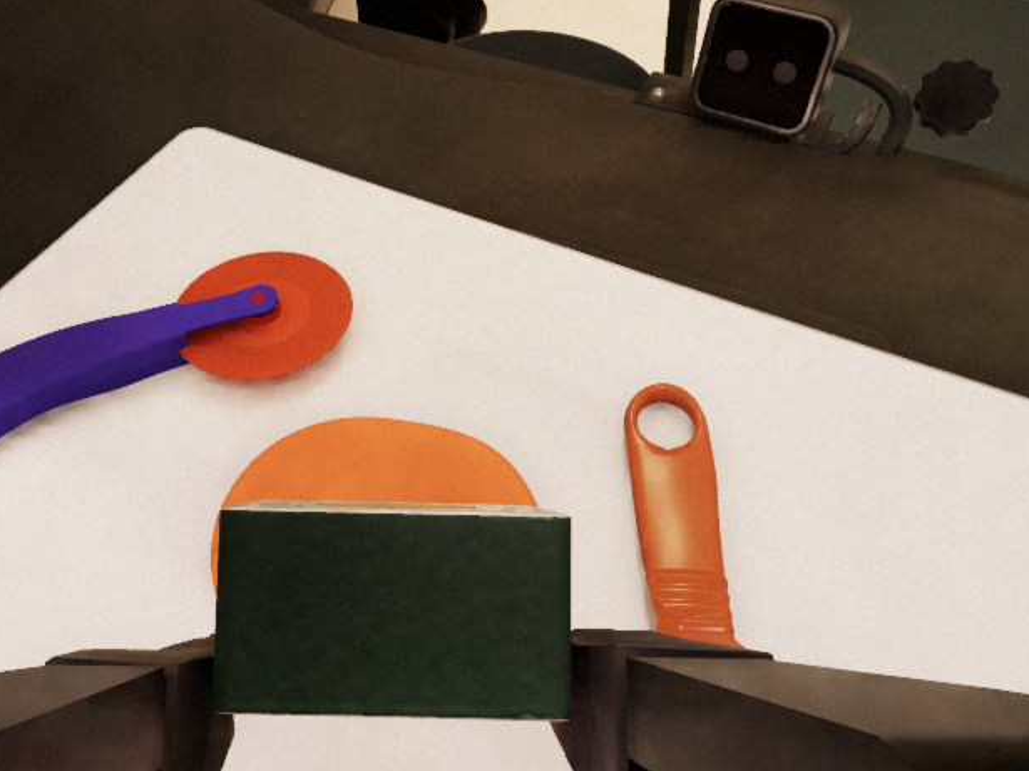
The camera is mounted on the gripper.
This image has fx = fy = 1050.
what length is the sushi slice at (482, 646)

Around 0.036 metres long.

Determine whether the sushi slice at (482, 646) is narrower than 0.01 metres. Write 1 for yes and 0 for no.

0

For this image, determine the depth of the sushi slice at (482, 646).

It's 0.105 metres away.

